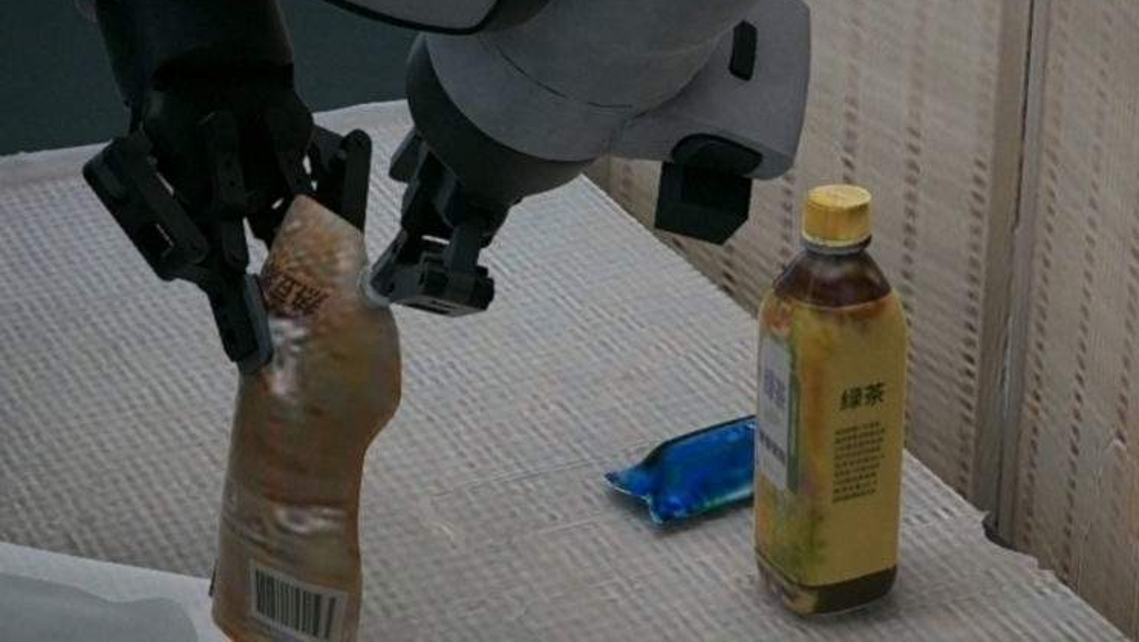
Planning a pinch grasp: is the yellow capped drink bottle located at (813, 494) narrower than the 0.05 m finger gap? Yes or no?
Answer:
No
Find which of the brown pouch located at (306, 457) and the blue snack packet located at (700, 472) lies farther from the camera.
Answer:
The blue snack packet
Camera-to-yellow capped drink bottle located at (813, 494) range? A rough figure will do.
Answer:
1.4 m
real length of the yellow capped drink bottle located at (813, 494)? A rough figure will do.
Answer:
0.2 m
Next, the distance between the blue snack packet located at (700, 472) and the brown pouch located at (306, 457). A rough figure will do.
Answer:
0.4 m
